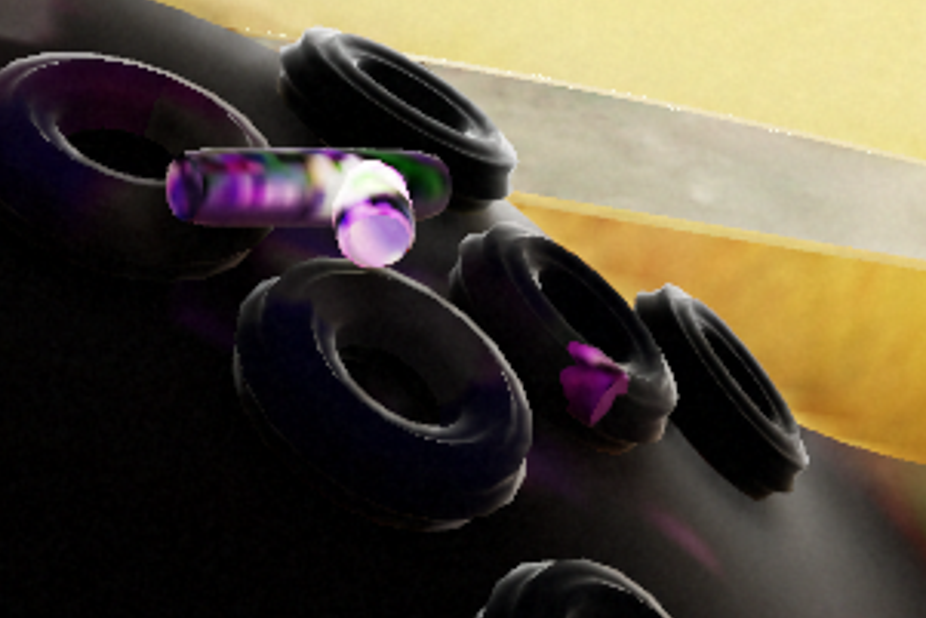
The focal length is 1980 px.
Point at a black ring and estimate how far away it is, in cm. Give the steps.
Location: (459, 447)
Edge pixels: (264, 279), (495, 510)
Apparent size = √((495 − 264)² + (510 − 279)²) = 327 px
True size ≈ 5.0 cm
Depth = focal length × true size / apparent size = 1980 × 5.0 / 327 = 30.3 cm
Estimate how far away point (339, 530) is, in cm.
29.5
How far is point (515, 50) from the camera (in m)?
0.462
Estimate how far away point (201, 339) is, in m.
0.311
